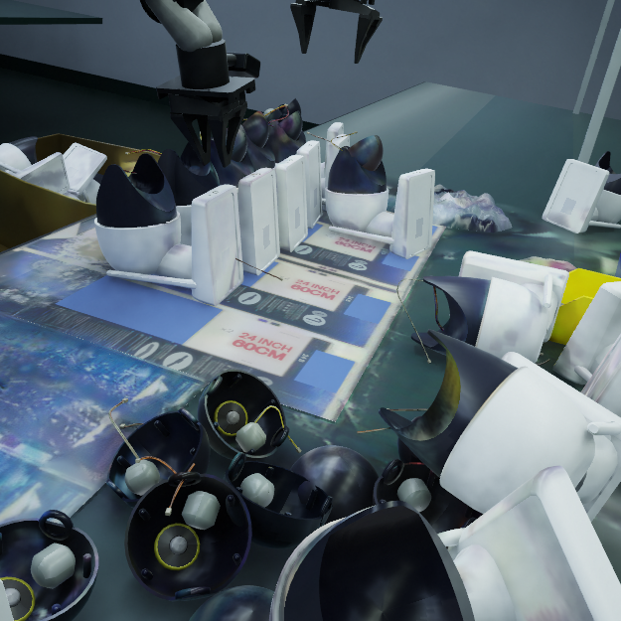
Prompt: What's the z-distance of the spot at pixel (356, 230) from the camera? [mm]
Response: 1228

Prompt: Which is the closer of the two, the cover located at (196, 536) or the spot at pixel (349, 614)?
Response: spot at pixel (349, 614)

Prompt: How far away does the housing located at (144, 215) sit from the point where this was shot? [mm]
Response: 893

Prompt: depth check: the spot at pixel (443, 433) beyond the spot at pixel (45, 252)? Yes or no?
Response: no

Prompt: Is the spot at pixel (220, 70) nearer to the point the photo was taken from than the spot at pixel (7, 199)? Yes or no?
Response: yes

